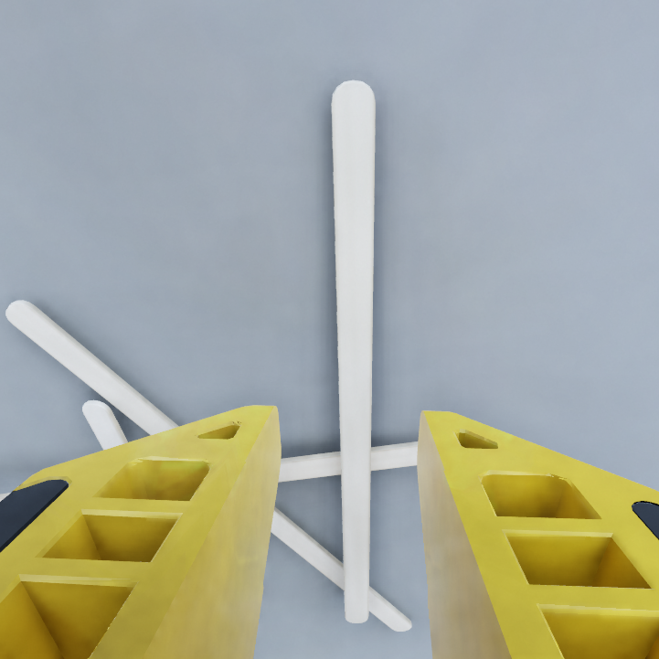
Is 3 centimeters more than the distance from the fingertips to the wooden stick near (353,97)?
Nope

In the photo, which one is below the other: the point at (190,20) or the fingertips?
The fingertips appear below the point at (190,20) in the photo.

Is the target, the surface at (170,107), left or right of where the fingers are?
My answer: left.

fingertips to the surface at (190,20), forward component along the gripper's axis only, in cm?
The surface at (190,20): 2.0 centimeters.

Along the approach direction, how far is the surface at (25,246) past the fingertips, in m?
It's 0.020 meters.

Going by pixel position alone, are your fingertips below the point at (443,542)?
Nope.

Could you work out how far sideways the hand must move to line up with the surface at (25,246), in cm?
For the surface at (25,246): 5.9 centimeters left.

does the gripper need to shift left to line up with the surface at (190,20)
Yep

